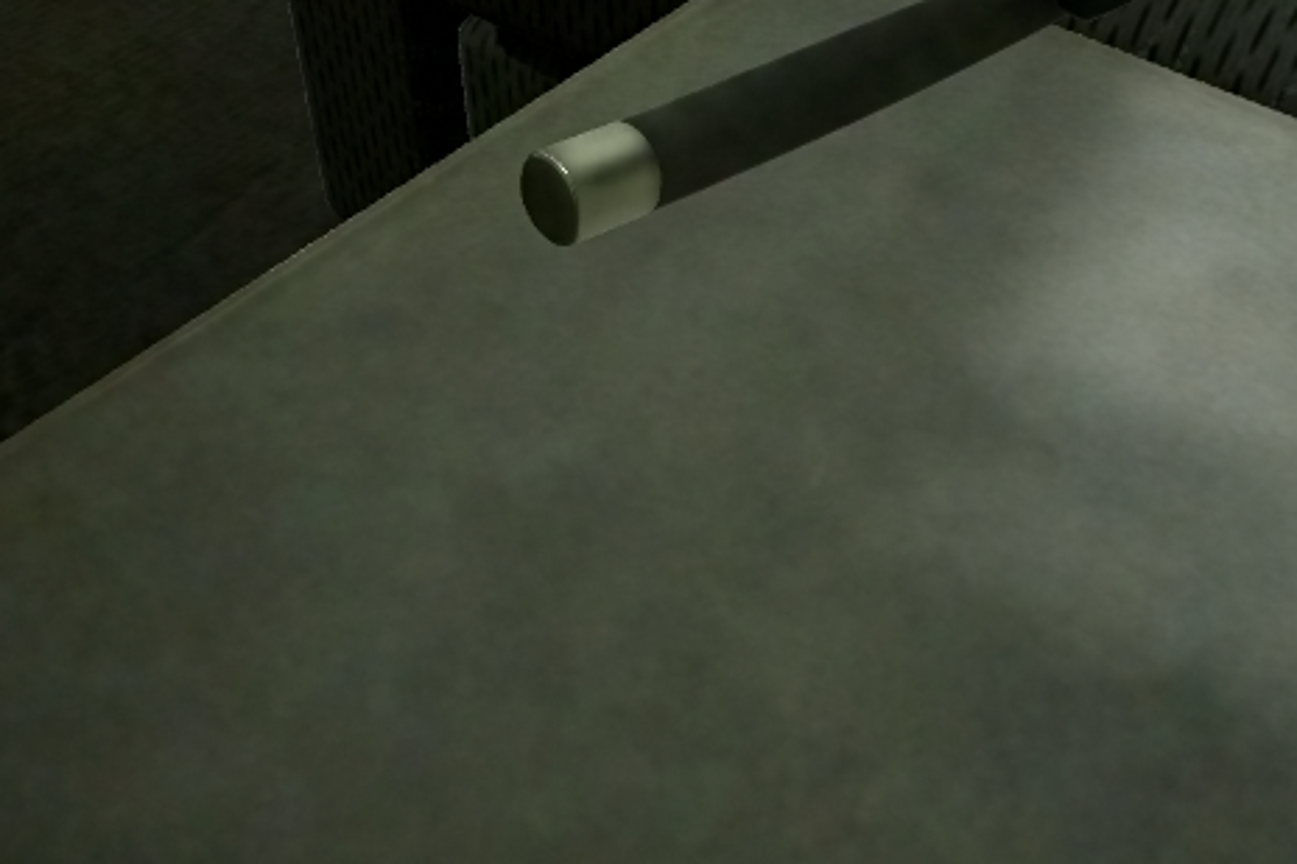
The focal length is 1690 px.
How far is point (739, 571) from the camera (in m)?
0.403
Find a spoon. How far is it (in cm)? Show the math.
Position in the image: (898, 68)
Edges: (780, 58), (813, 141)
Size in the image = √((813 - 780)² + (141 - 58)²) = 89 px
Physical size ≈ 1.3 cm
Distance from the camera = focal length · physical size / size in the image = 1690 · 1.3 / 89 = 24.7 cm
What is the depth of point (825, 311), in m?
0.476
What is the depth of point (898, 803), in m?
0.358
